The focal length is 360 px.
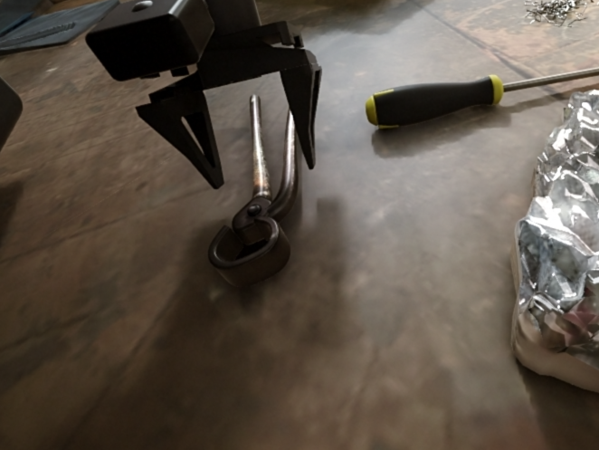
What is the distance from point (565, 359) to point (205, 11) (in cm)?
22.8

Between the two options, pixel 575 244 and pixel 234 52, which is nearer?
pixel 575 244

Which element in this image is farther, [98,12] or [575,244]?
[98,12]

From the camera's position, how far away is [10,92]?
40.9 centimetres

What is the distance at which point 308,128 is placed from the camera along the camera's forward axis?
0.799 ft

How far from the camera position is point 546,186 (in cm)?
19.3

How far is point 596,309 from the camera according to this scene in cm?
13.4

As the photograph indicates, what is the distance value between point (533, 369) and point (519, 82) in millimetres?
226

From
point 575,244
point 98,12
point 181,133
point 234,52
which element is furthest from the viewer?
point 98,12

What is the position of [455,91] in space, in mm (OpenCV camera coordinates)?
(131, -111, 269)

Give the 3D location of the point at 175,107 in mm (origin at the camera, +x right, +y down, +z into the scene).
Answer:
(-83, -83, 253)

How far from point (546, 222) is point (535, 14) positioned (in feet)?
1.041

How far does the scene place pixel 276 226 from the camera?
0.797 feet

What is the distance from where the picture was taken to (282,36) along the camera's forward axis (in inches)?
8.23

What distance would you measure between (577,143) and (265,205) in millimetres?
216

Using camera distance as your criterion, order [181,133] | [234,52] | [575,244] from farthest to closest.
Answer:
[181,133], [234,52], [575,244]

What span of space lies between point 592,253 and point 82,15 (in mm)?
1055

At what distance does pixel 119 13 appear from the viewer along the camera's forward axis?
163 mm

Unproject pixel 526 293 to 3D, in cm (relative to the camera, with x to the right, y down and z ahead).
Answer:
(10.6, 3.2, 15.7)

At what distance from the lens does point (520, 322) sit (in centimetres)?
14.9

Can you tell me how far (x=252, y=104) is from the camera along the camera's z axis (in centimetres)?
37.6

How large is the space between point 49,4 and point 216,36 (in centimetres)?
117.4
